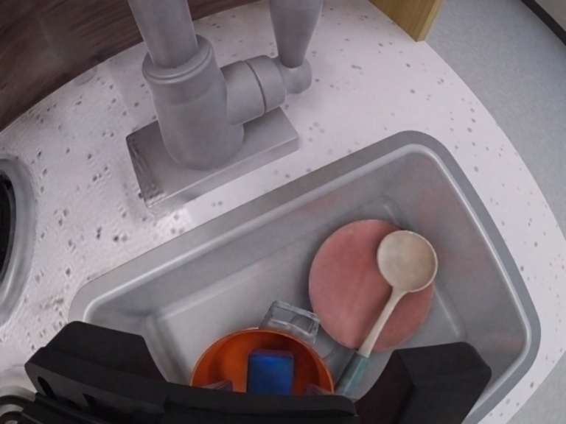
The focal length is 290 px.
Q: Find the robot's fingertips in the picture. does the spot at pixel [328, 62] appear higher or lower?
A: higher
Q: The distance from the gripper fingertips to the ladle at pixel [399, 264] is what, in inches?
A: 5.1in
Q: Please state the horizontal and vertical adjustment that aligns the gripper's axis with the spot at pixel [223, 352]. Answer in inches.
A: left 1.4in, down 0.6in
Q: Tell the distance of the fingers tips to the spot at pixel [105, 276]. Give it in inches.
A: 4.3in
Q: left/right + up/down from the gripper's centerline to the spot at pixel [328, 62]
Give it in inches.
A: right 1.6in, up 7.3in
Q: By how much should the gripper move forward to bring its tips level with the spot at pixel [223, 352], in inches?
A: 1.7in
